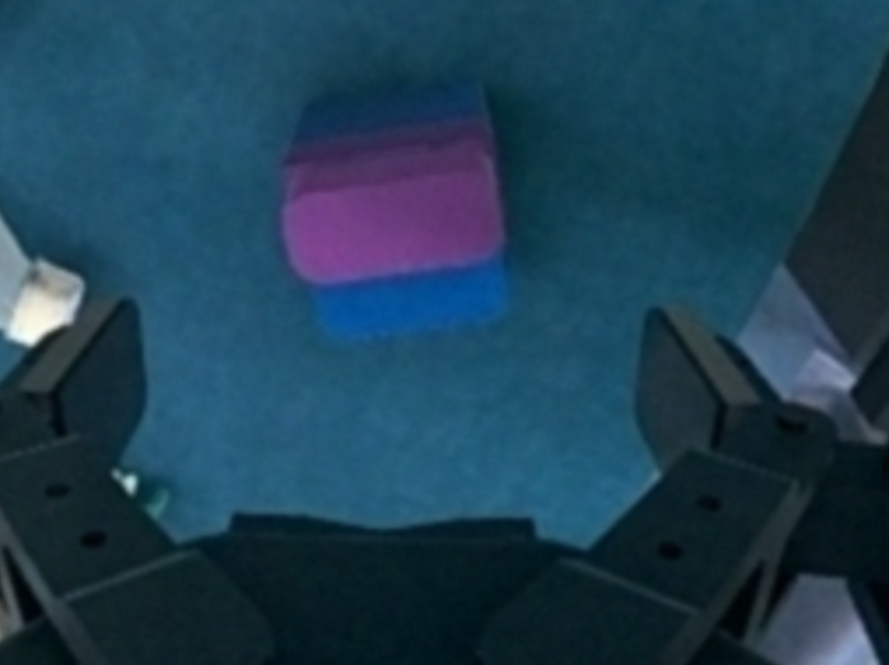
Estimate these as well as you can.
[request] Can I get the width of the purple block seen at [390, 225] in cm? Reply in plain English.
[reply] I'd say 6 centimeters.
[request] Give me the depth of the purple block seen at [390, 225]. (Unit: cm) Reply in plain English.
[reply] It's 25 centimeters away.
